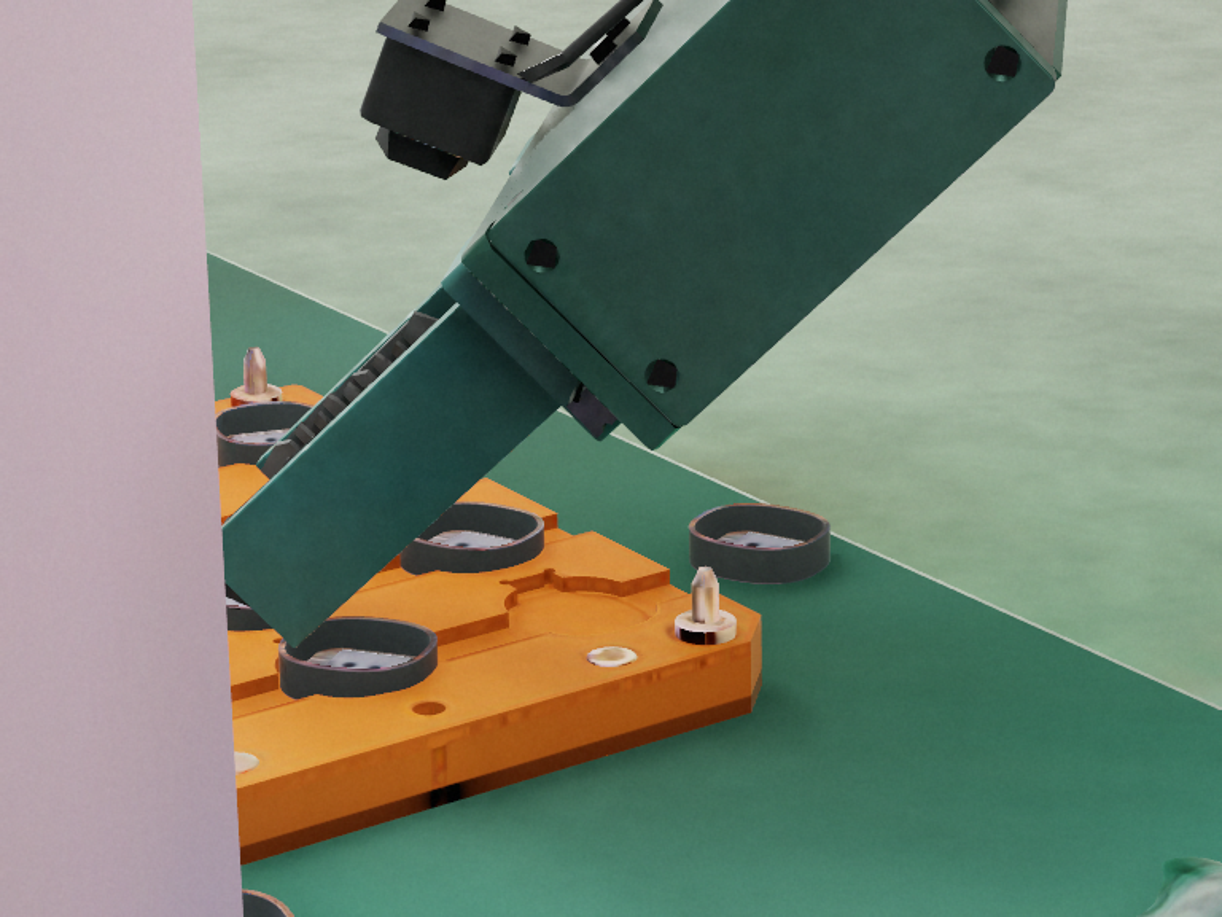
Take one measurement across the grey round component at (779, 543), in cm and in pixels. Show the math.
Actual size ≈ 2.9 cm
Edge pixels: (689, 543), (830, 543)
Size in pixels = 830 - 689 = 141 px
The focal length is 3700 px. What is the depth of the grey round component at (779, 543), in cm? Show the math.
Distance = focal length · actual size / size in pixels = 3700 · 2.9 / 141 = 76.1 cm
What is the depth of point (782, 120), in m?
0.563
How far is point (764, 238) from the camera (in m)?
0.570
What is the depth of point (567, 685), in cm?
67.2
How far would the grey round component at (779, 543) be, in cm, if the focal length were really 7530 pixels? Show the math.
Distance = focal length · actual size / size in pixels = 7530 · 2.9 / 141 = 154.9 cm
